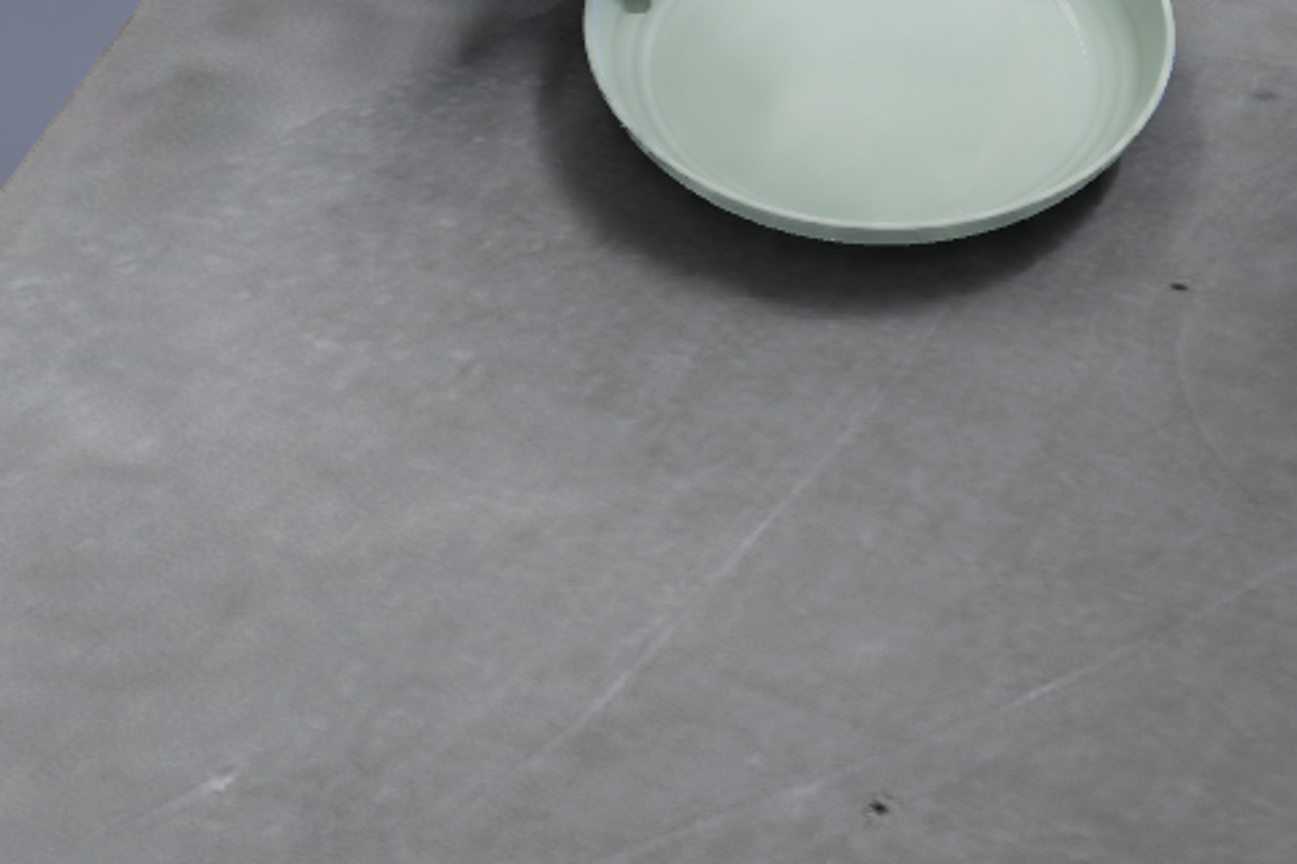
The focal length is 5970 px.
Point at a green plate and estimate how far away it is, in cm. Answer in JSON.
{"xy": [897, 58], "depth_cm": 201.9}
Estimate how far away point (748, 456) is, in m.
1.90
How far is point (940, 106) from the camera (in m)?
2.00
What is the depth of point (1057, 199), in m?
1.94
